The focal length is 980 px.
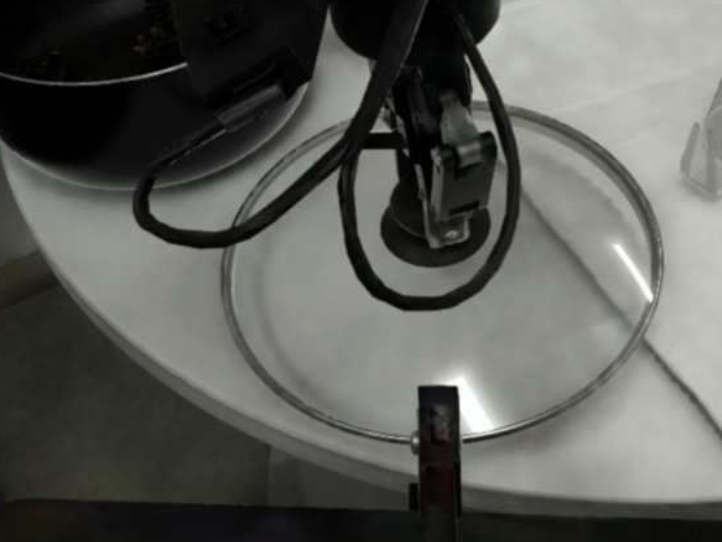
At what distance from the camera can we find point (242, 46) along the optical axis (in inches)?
13.40

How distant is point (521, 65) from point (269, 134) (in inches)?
7.50

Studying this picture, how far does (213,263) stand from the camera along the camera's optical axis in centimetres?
60.9

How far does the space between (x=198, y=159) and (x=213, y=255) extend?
0.208 feet

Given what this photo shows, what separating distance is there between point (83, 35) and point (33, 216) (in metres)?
0.187

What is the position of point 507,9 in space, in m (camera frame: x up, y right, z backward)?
(0.199, 0.112, -0.740)

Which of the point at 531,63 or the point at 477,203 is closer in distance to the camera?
the point at 477,203

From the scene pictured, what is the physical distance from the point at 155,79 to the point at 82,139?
67mm

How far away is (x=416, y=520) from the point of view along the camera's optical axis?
382 millimetres

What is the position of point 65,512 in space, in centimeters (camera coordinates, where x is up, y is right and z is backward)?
(-9.6, -11.8, -39.5)

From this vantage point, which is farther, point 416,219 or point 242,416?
point 242,416

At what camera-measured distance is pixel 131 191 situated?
0.655 meters

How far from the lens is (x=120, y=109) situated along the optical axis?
577 mm

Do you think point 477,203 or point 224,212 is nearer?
point 477,203

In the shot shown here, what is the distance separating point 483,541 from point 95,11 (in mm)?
563

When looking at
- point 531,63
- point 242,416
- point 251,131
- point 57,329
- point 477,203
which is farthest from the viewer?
point 57,329

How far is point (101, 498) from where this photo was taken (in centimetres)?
134.7

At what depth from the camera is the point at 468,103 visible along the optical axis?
419mm

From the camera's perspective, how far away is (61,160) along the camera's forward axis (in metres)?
0.618

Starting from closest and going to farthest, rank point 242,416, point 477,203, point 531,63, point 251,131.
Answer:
point 477,203 < point 242,416 < point 251,131 < point 531,63

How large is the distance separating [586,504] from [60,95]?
0.370 meters

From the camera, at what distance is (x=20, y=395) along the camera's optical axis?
57.71 inches

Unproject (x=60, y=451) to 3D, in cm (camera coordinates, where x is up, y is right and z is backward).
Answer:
(-25.5, -42.5, -139.9)
